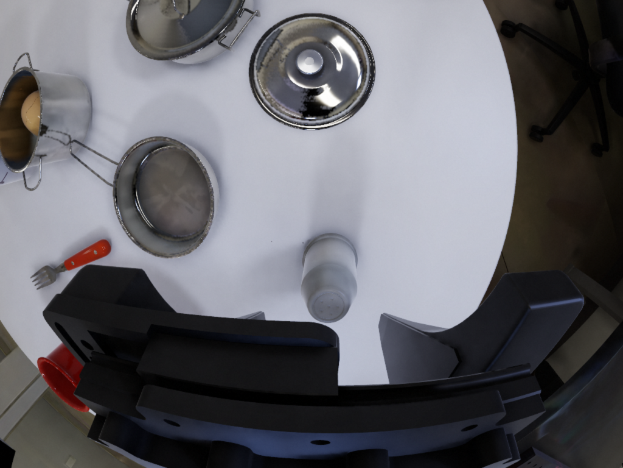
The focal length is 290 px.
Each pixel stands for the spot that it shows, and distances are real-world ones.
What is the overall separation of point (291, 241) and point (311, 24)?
17.1cm

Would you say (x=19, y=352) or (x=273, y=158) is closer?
(x=273, y=158)

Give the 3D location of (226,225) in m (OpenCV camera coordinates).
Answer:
(-0.071, -0.007, 0.234)

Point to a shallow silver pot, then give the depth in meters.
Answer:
(244, 17), 0.163 meters

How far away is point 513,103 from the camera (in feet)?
0.606

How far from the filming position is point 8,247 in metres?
0.268

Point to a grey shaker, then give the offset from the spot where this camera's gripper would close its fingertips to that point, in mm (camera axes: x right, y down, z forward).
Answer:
(324,298), offset (2, -10, 9)

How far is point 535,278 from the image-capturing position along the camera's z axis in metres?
0.047

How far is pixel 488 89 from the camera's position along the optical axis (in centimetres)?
18.4

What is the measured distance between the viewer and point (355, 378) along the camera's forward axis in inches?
11.07

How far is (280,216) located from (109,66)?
0.220m

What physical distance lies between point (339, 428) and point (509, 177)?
0.254 metres

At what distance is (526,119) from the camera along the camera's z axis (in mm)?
813

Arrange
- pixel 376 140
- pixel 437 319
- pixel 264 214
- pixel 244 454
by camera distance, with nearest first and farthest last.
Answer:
pixel 244 454
pixel 376 140
pixel 264 214
pixel 437 319

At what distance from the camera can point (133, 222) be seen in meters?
0.223

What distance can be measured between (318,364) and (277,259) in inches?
8.16

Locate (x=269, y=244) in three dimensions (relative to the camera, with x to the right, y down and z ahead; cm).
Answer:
(-3.4, 0.8, 23.7)

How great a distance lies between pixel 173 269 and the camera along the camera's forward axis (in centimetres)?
25.1

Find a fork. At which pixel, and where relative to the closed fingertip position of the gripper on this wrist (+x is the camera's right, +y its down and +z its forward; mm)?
(86,255), offset (-243, -25, 81)

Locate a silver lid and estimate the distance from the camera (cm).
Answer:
[313,58], 16.9 cm

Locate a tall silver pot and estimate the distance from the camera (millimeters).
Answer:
(62, 102), 164 millimeters

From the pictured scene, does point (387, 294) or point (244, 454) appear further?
point (387, 294)

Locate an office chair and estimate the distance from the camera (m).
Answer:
(586,76), 0.587 m
